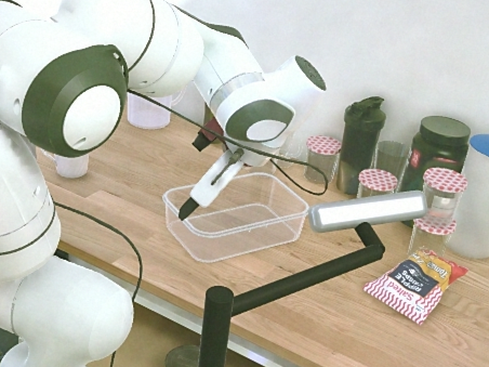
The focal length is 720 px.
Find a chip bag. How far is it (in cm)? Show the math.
Position in the image: (404, 283)
Edge pixels: (399, 264), (439, 300)
Span in pixels = √((439 - 399)² + (300 - 264)²) = 54 px
Physical span ≈ 10.1 cm
Distance = focal length · physical span / span in pixels = 720 · 10.1 / 54 = 134.7 cm
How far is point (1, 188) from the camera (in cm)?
70.7
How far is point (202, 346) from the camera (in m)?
0.619
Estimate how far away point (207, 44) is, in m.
1.023
